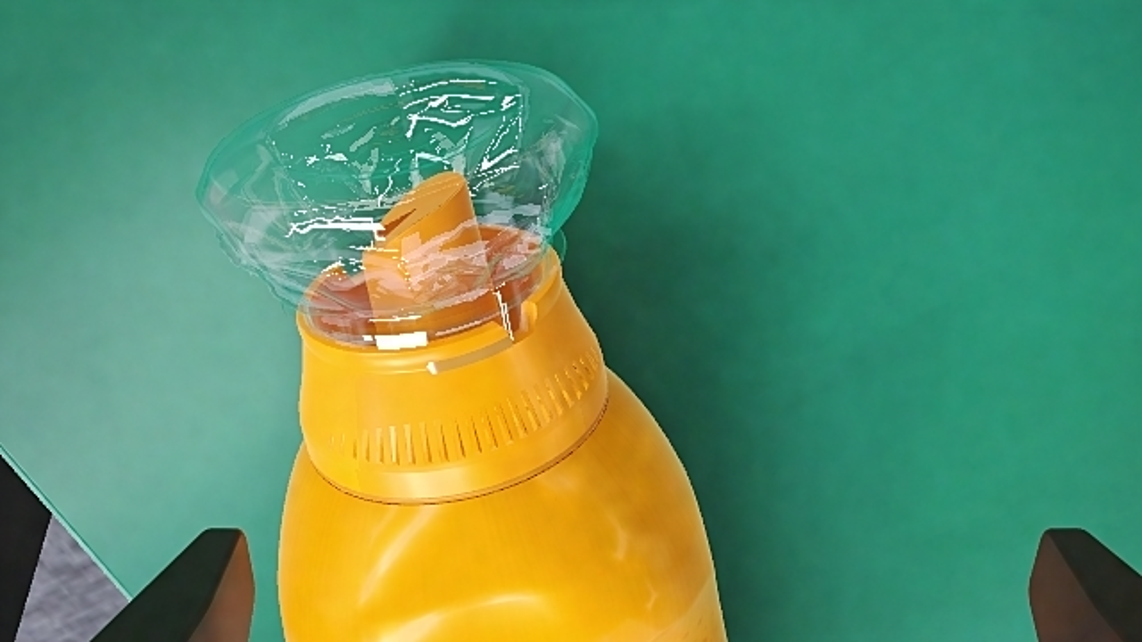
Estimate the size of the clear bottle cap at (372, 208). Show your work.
Actual span ≈ 5.8 cm
Edge pixels: (210, 221), (583, 192)
Span in pixels = √((583 - 210)² + (221 - 192)²) = 374 px
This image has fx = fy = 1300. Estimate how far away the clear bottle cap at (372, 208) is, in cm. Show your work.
Depth = focal length × actual span / span in pixels = 1300 × 5.8 / 374 = 20.2 cm
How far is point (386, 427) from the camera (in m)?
0.21
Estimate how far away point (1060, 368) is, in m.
0.30
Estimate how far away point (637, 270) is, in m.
0.27
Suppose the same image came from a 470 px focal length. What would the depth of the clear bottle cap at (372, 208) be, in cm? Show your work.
Depth = focal length × actual span / span in pixels = 470 × 5.8 / 374 = 7.3 cm
